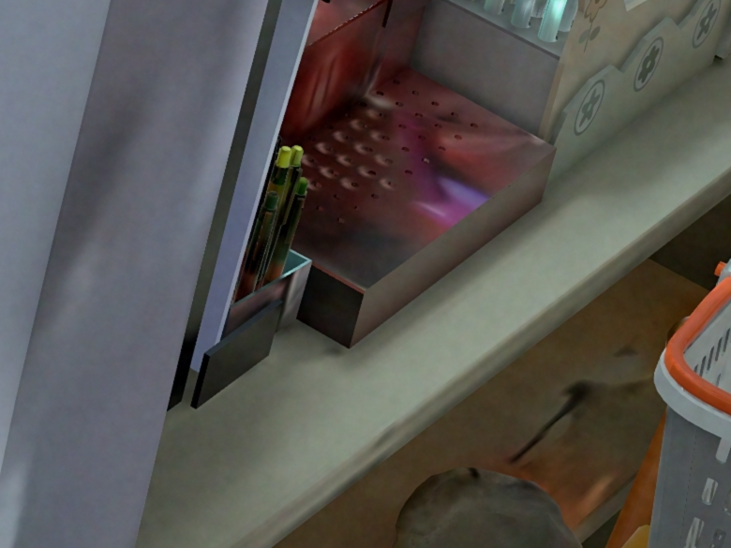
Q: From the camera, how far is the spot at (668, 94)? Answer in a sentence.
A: The depth of the spot at (668, 94) is 2.58 metres.
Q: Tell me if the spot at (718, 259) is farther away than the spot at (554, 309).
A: Yes.
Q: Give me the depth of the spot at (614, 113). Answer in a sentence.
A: From the lens, the spot at (614, 113) is about 2.50 metres away.
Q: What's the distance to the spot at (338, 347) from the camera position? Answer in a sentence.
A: Measured from the camera, the spot at (338, 347) is 2.25 metres away.
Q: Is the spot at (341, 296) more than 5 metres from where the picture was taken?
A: No.
